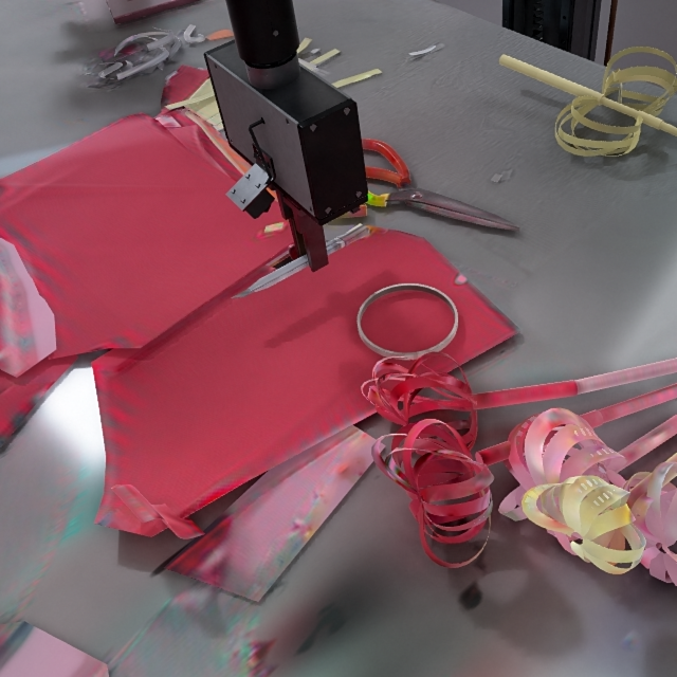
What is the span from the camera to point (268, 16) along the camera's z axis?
51.2 cm

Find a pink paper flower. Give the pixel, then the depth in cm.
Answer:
(530, 471), 49.8 cm

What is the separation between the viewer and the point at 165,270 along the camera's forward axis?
743 mm

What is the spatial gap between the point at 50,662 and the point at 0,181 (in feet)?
1.844

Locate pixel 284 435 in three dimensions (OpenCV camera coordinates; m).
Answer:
(-0.041, 0.072, 0.598)

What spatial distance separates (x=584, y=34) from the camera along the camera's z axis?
1.346 metres

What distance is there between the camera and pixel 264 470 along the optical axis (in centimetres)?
58.3

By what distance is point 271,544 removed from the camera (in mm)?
552

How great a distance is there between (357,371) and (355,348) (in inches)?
1.05

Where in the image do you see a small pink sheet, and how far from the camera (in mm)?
(306, 479), 584 mm

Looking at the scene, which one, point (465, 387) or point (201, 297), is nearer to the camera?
point (465, 387)

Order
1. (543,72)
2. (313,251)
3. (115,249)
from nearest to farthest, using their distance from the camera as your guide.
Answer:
1. (313,251)
2. (115,249)
3. (543,72)

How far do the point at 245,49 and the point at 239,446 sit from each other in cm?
27.9

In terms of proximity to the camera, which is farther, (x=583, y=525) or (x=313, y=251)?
(x=313, y=251)

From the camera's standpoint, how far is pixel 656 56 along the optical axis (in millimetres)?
2275

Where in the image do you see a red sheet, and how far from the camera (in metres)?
[146, 211], 0.809 metres

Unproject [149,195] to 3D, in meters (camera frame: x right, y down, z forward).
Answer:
(-0.195, -0.148, 0.827)

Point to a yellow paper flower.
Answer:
[652, 73]

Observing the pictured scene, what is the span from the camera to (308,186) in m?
0.556

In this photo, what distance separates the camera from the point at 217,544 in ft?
1.830

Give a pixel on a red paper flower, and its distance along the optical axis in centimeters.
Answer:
[459,486], 48.0 centimeters

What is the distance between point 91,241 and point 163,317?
14.9 cm
